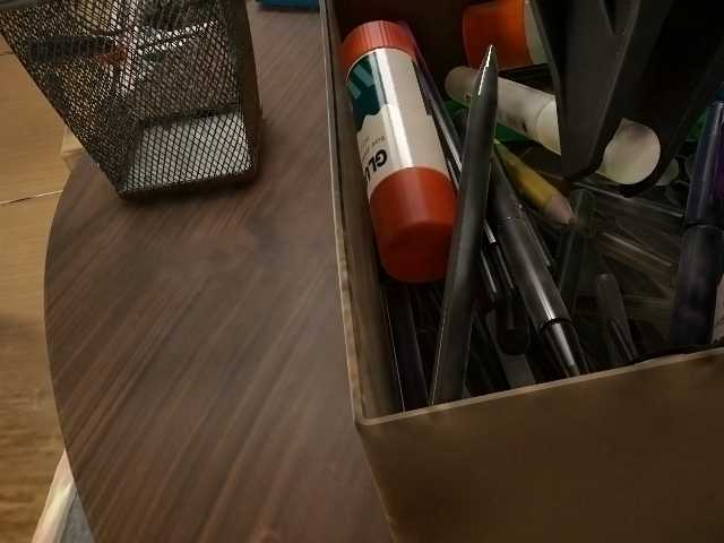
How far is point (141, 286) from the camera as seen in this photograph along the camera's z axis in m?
0.343

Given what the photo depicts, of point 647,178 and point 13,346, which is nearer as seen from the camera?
point 647,178

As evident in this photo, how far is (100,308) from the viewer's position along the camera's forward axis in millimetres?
338

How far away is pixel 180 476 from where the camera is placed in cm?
26.8

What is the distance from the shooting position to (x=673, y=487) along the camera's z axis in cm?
16.1

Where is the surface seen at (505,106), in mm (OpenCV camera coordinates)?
(46, -53, 264)

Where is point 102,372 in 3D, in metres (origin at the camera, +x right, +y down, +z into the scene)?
(-0.099, 0.038, 0.310)

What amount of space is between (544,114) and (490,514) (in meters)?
0.122

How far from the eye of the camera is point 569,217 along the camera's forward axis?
204 millimetres

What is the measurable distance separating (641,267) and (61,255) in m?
0.251

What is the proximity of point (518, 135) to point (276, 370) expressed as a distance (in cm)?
13.0

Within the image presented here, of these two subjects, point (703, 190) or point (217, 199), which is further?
point (217, 199)

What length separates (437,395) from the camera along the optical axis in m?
0.208

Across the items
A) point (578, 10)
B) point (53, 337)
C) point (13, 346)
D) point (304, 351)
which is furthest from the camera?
point (13, 346)

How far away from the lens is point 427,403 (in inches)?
8.78

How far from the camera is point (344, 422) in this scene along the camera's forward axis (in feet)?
0.894

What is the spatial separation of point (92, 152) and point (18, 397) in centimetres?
141.2
